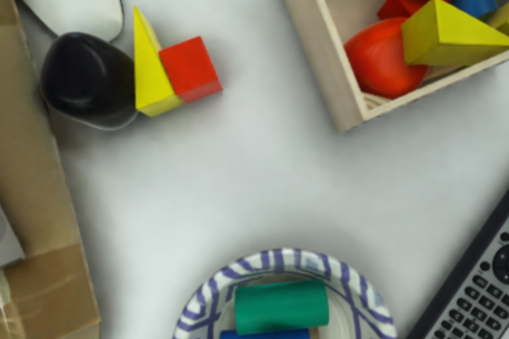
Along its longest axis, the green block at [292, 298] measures 6 cm.
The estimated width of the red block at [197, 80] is 3 cm.
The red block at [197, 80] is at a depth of 20 cm.
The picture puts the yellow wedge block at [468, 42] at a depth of 17 cm.
